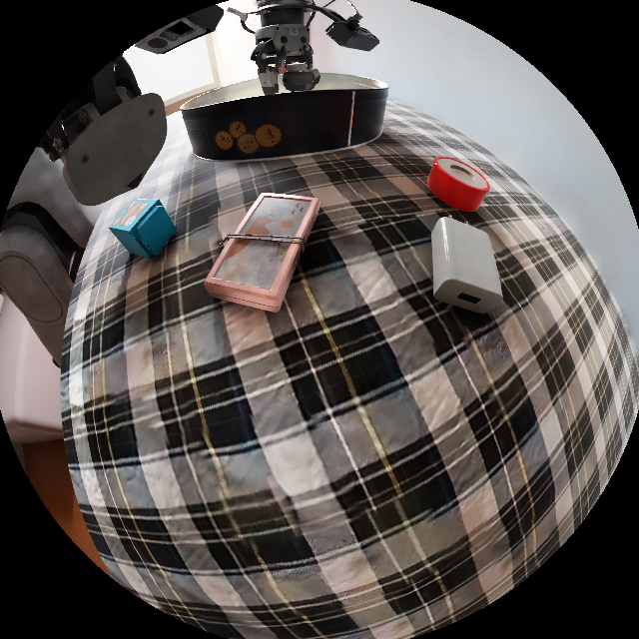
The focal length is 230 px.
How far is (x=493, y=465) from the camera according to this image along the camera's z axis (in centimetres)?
7.4

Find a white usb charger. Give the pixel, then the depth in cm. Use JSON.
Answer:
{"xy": [471, 275], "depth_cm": 9.3}

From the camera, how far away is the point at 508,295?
4.49 inches

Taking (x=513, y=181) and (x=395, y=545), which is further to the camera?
(x=513, y=181)

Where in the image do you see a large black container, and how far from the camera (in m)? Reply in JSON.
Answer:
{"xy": [235, 128], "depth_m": 0.143}

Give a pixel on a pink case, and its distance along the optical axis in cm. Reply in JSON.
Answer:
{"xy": [286, 218], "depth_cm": 11.8}

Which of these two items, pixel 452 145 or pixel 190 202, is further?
pixel 452 145

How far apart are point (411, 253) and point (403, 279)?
0.070ft

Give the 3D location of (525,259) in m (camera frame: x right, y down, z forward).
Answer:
(0.169, -0.049, 0.129)

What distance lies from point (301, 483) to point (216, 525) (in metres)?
0.05

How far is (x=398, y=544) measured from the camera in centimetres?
6.2

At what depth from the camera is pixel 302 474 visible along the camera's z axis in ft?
0.26

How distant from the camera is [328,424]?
0.09m

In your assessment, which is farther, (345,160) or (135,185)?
(345,160)

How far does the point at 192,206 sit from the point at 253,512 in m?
0.20

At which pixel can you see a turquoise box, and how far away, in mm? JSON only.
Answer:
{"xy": [146, 228], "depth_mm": 106}

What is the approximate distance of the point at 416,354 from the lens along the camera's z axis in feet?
0.33

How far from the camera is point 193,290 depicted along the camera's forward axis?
115 mm

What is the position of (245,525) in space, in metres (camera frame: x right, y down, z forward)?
(-0.032, 0.090, 0.067)

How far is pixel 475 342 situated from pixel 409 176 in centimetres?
15.3

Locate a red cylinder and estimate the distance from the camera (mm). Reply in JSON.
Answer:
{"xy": [464, 190], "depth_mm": 128}

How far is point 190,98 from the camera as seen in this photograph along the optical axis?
0.78 metres
